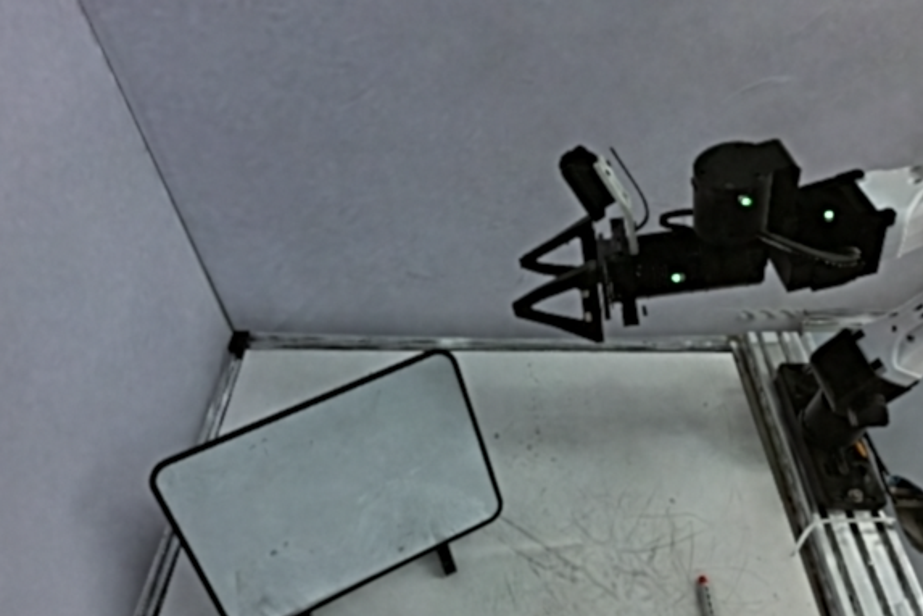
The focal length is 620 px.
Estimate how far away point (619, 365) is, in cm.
87.7
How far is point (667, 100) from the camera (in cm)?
66.1
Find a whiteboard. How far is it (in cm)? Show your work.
Pixel: (355, 478)
Edge pixels: (188, 560), (475, 417)
Size in the image = √((475 − 188)² + (560 − 417)²) = 321 px
Physical size ≈ 30.2 cm
Distance = focal length × physical size ÷ size in the image = 620 × 30.2 ÷ 321 = 58.3 cm
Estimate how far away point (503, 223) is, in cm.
78.4
